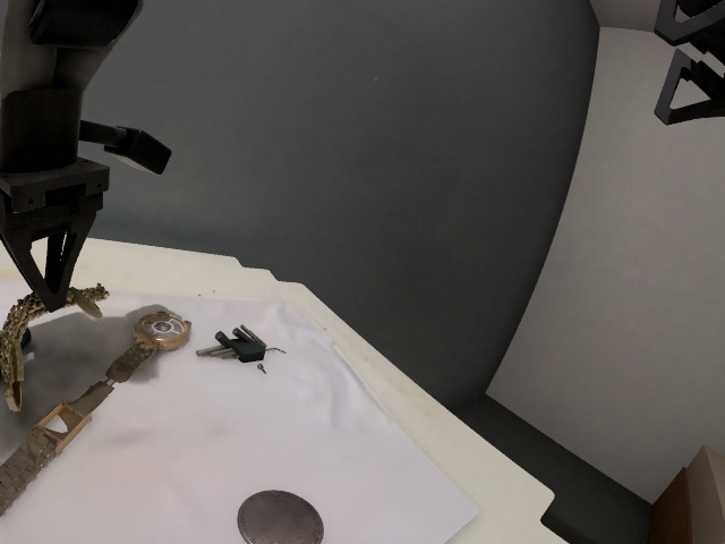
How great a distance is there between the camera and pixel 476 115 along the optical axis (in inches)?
37.64

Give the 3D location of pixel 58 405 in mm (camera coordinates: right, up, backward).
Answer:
(-208, -91, -142)

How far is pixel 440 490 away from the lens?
0.697 ft

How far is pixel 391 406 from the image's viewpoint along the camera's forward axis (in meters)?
0.32

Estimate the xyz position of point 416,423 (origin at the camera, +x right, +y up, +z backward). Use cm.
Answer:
(5.4, -15.2, -30.2)

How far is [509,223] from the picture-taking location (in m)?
1.33

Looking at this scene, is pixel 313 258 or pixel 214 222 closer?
pixel 214 222

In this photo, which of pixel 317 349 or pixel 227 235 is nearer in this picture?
pixel 317 349

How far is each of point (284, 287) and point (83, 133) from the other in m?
0.44

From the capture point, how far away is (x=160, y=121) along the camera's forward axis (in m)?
0.47

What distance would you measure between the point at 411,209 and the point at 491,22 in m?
0.74

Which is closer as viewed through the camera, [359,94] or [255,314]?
[255,314]

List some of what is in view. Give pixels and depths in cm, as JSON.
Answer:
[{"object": "small gold watch", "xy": [35, 309], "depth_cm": 14.4}, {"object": "large gold watch", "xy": [37, 449], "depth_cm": 10.5}]

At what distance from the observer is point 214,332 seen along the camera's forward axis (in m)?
0.33

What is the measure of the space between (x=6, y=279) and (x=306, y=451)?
39.8 cm

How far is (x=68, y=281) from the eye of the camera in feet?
0.53

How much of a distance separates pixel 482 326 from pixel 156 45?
1628 mm

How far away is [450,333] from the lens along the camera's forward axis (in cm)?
135.4
